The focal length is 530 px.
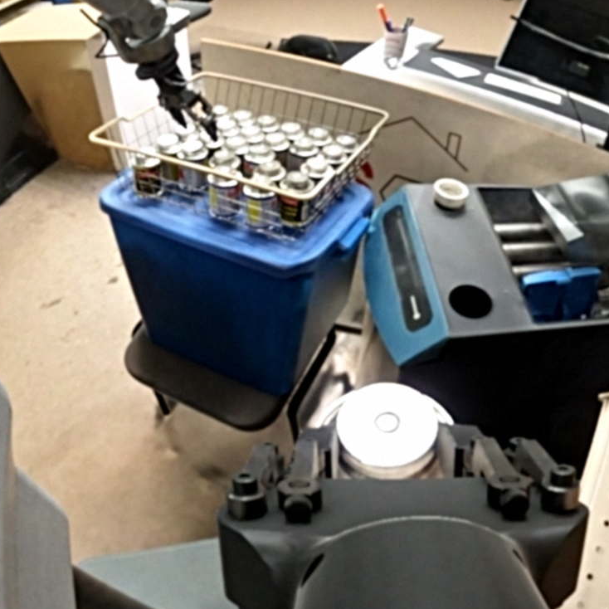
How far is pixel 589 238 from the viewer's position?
94.4 centimetres

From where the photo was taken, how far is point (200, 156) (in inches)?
43.50

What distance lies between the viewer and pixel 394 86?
4.985ft

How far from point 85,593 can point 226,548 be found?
524mm

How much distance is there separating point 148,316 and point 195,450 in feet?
1.83

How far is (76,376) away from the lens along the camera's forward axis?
184.9cm

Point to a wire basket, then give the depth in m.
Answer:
(333, 173), 0.937 m

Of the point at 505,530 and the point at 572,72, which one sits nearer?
the point at 505,530

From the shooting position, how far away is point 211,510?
150.4 cm

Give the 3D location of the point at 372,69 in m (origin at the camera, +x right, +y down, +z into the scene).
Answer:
(0.222, -0.821, 1.696)

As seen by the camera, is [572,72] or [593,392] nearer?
[593,392]

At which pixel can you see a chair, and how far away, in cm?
(248, 411), 122.3 cm

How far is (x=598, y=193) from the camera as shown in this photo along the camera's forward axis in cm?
100.1

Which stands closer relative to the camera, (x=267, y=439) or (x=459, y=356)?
(x=459, y=356)

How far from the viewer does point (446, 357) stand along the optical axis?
3.159 feet

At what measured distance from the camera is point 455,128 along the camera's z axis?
1502mm

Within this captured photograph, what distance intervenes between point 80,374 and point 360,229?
1.30m

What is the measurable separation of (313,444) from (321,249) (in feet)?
2.79

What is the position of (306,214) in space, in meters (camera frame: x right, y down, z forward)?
(0.003, -0.183, 1.059)
